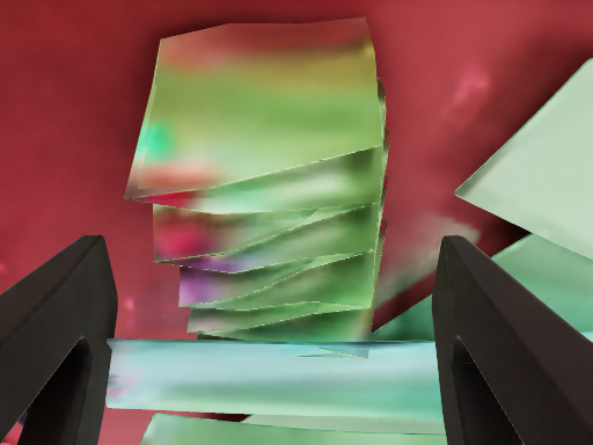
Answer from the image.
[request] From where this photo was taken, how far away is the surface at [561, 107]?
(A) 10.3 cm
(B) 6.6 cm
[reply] A
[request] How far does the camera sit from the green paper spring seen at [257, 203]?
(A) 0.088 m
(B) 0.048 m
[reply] A
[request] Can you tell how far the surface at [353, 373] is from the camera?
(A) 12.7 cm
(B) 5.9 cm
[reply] A
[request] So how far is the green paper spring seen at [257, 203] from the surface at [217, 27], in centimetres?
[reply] 3.2 cm
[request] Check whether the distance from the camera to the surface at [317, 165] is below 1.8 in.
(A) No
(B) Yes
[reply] A
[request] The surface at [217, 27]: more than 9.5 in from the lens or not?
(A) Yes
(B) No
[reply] B
